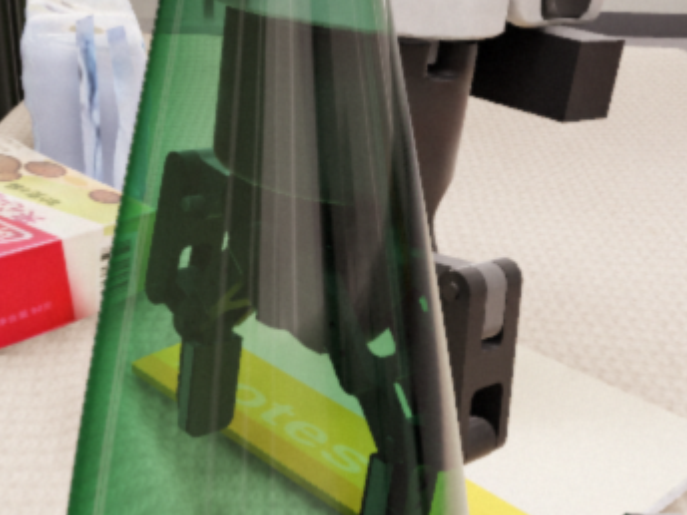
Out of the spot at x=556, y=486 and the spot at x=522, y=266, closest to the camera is the spot at x=556, y=486.
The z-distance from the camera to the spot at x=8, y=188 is 56.6 cm.
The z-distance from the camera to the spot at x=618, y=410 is 46.9 cm.
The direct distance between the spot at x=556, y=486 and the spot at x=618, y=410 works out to 6.4 cm.
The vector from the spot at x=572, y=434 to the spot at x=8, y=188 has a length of 31.0 cm.
